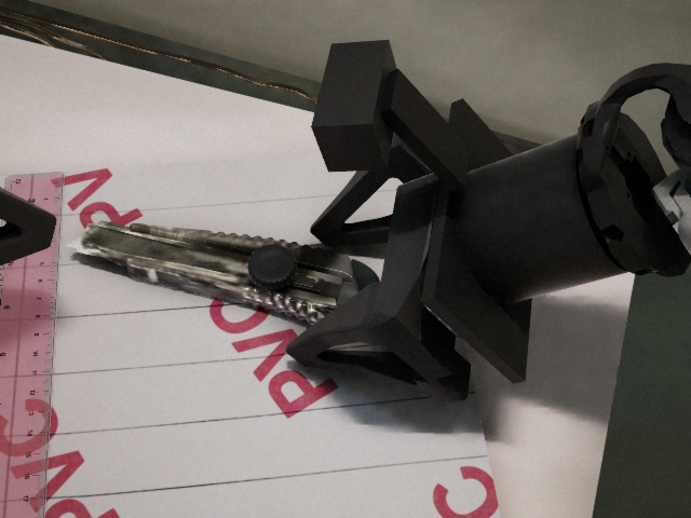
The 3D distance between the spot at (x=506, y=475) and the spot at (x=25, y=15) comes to 0.394 metres.
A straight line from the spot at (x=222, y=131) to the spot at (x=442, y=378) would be 0.209 metres long.
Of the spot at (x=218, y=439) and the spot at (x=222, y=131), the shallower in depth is the spot at (x=218, y=439).
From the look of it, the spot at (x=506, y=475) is 0.465 metres from the camera.
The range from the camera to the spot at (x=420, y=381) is 0.444 metres.
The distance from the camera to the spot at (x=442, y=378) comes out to 0.440 metres.
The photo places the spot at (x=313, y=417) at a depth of 0.474 metres.
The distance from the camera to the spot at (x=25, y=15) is 0.640 metres.
